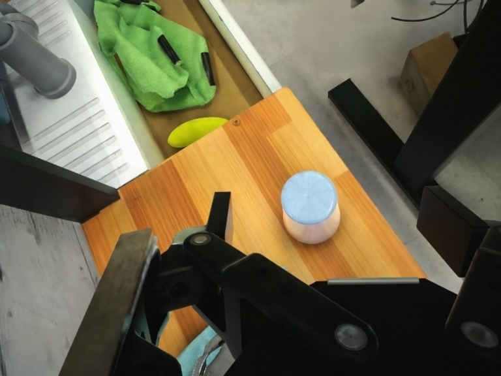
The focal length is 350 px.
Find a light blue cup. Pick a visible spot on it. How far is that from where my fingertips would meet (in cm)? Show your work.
Where the fingertips would meet: pixel (320, 193), depth ≈ 16.9 cm
Light blue cup: pixel (306, 200), depth ≈ 23.7 cm
Forward = object depth - fingertip depth = 23.7 - 16.9 = 6.8 cm
Right of the fingertips ≈ 0.4 cm
Down from the fingertips ≈ 0.6 cm
Total distance = √(forward² + right² + down²) = √(6.8² + 0.4² + 0.6²) = 6.8 cm
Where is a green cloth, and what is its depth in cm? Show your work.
Pixel: (143, 49)
Edges: (107, 59), (206, 44)
Size in the image = √((206 - 107)² + (59 - 44)²) = 100 px
Real size ≈ 14.4 cm
Depth = focal length · real size / size in the image = 350 · 14.4 / 100 = 50.4 cm
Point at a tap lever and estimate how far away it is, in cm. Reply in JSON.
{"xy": [6, 11], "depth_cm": 36.5}
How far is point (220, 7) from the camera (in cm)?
39.9
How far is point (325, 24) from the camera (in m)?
1.016
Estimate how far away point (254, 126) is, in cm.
33.5
